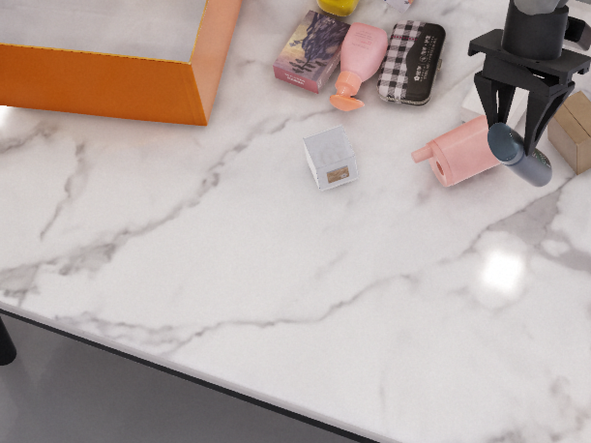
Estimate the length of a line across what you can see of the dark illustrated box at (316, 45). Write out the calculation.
True span ≈ 8.6 cm
Opposite edges: (292, 83), (334, 18)
Span in the image = sqrt((334 - 292)^2 + (83 - 18)^2) = 77 px
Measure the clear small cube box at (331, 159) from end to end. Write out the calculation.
True span ≈ 5.9 cm
Opposite edges: (321, 130), (340, 184)
Span in the image = sqrt((340 - 321)^2 + (184 - 130)^2) = 57 px
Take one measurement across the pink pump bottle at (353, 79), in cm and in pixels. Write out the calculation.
True span ≈ 9.7 cm
Opposite edges: (343, 110), (371, 26)
Span in the image = sqrt((371 - 343)^2 + (110 - 26)^2) = 89 px
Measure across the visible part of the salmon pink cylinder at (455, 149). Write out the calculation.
True span ≈ 5.1 cm
Opposite edges: (446, 132), (469, 177)
Span in the image = sqrt((469 - 446)^2 + (177 - 132)^2) = 51 px
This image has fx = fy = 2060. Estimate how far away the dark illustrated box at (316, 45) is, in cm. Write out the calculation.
Depth = focal length * true span / span in the image = 2060 * 8.6 / 77 = 230.1 cm
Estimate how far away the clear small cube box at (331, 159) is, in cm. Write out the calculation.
Depth = focal length * true span / span in the image = 2060 * 5.9 / 57 = 213.2 cm
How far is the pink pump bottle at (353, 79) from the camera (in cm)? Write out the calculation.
Depth = focal length * true span / span in the image = 2060 * 9.7 / 89 = 224.5 cm
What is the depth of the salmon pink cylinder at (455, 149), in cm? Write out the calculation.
Depth = focal length * true span / span in the image = 2060 * 5.1 / 51 = 206.0 cm
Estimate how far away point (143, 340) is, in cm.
205.9
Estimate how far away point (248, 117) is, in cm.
219.4
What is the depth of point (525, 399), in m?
1.987
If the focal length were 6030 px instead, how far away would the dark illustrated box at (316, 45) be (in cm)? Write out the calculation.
Depth = focal length * true span / span in the image = 6030 * 8.6 / 77 = 673.5 cm
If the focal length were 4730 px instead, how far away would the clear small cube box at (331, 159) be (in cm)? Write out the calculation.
Depth = focal length * true span / span in the image = 4730 * 5.9 / 57 = 489.6 cm
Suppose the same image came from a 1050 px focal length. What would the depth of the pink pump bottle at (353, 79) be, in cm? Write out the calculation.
Depth = focal length * true span / span in the image = 1050 * 9.7 / 89 = 114.4 cm
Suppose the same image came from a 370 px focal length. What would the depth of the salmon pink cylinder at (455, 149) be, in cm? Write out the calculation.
Depth = focal length * true span / span in the image = 370 * 5.1 / 51 = 37.0 cm
